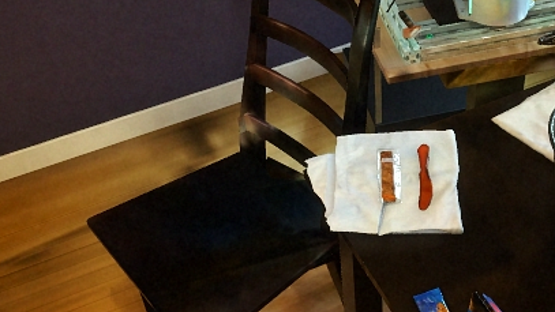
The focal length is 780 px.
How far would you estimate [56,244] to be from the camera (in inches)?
99.18

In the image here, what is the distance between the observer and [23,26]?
245.4 cm

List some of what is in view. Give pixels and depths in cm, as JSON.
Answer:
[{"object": "orange plastic knife", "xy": [424, 172], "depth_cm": 148.7}, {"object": "black chair", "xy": [233, 215], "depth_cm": 191.3}, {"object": "brown snack bar", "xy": [386, 173], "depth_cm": 147.6}, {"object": "white cloth", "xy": [348, 210], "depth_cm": 144.7}]

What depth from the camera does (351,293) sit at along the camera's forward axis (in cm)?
178.7

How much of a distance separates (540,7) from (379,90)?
43.3 centimetres

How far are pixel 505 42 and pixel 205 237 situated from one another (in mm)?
843

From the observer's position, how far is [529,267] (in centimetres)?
133.4

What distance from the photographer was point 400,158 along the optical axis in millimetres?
1533

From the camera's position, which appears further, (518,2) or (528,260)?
(518,2)

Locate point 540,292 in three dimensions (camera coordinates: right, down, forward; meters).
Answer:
(0.438, 0.227, 1.295)

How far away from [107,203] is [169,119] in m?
0.41

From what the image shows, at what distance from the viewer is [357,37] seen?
1.54 m

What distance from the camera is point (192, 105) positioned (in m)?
2.87

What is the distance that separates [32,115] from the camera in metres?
2.66

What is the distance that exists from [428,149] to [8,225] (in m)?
1.61

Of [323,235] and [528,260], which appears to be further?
[323,235]

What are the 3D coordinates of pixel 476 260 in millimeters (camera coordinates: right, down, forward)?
(347, 183, 1356)

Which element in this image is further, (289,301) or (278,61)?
(278,61)
